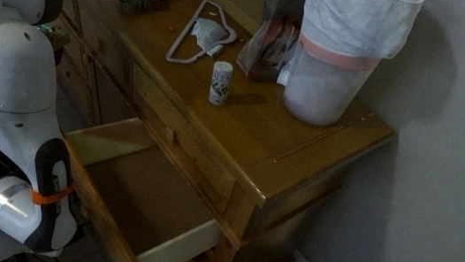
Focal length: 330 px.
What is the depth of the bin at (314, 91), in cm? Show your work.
Real size ≈ 16.5 cm
Opposite edges: (288, 75), (351, 100)
Apparent size = √((351 - 288)² + (100 - 75)²) = 68 px
Depth = focal length × real size / apparent size = 330 × 16.5 / 68 = 80.1 cm
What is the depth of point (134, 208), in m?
1.058
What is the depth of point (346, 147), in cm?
79.9
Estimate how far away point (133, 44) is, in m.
0.842
